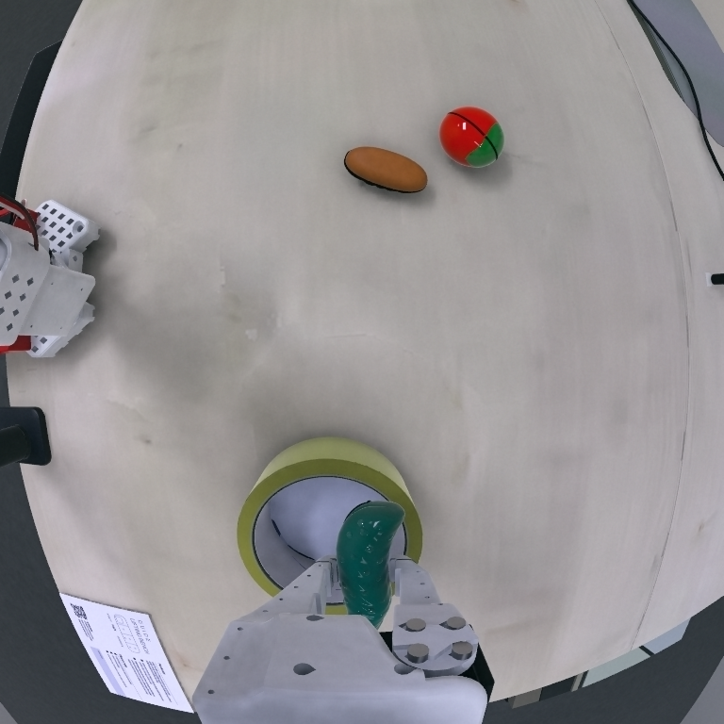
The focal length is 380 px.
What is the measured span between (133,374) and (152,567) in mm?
144

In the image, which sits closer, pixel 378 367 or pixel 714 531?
pixel 378 367

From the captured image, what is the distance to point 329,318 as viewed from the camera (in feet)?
0.718

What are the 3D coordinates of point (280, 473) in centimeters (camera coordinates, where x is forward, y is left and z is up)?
(17.5, 4.0, -5.4)

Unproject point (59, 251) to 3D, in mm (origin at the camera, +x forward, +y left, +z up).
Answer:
(183, 198, 73)

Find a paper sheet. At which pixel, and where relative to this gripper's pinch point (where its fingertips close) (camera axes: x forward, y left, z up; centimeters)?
[138, 676], offset (7.1, 21.5, -21.0)

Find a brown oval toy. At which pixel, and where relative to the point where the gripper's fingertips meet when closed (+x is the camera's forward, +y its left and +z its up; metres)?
(409,176), offset (0.045, -0.024, 0.194)

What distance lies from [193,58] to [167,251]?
164 millimetres

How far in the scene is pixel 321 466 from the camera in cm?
17.5

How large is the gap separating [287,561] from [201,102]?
0.316 meters

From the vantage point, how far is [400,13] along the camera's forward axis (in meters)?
0.210

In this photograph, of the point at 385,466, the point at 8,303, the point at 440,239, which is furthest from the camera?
the point at 440,239

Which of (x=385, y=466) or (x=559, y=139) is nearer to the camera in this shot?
(x=385, y=466)

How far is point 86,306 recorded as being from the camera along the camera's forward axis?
0.192 metres

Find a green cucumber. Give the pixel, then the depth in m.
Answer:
[368, 522], 0.133 m

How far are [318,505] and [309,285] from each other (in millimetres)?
135

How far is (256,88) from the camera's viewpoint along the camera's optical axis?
0.209 meters

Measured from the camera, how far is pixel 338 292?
21.8 cm

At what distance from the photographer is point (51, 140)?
0.200m

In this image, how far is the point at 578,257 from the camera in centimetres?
22.5
